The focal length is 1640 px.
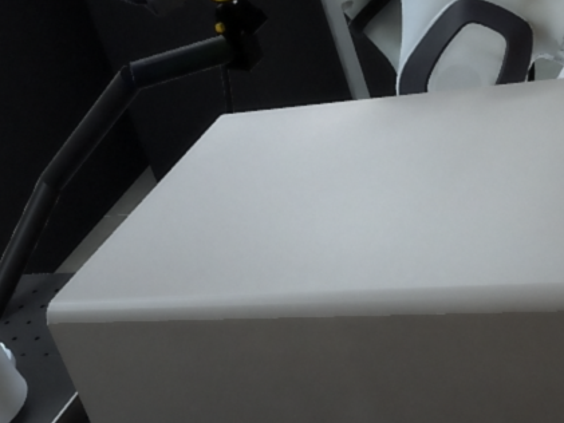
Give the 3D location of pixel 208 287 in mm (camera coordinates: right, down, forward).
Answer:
(-28, 29, 632)

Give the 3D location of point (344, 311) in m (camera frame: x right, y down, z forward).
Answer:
(0.023, 0.036, 0.595)

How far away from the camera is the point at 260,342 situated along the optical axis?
2.031 feet

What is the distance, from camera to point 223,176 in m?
0.72

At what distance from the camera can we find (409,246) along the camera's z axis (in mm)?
612

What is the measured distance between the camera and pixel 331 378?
61.4cm

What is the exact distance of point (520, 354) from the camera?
57.3cm

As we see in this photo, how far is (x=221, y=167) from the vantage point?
0.73 metres

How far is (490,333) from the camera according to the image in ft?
1.88

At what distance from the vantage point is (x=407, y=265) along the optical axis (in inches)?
23.63

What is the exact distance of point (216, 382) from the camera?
2.101ft
